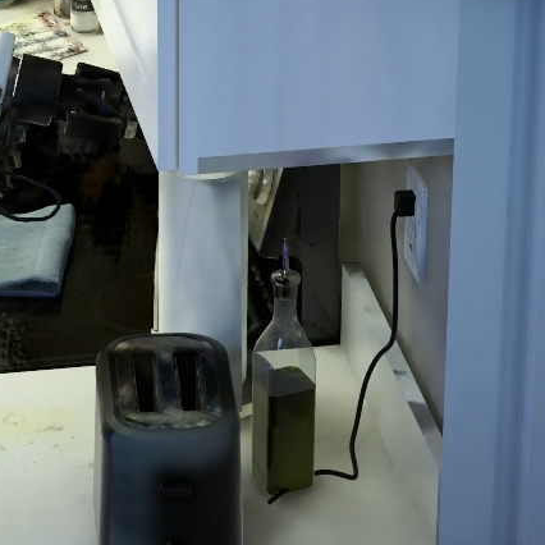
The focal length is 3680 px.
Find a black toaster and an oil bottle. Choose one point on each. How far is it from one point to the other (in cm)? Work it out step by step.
Black toaster: at (173, 394), depth ~ 388.8 cm
Oil bottle: at (278, 379), depth ~ 400.0 cm
Offset across the image ~ 11.4 cm
Depth offset = 400.0 - 388.8 = 11.2 cm
Total distance = sqrt(offset across the image**2 + depth offset**2) = sqrt(11.4**2 + 11.2**2) = 16.0 cm
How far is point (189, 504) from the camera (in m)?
3.847
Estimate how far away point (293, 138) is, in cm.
372.4
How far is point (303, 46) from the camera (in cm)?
367.9
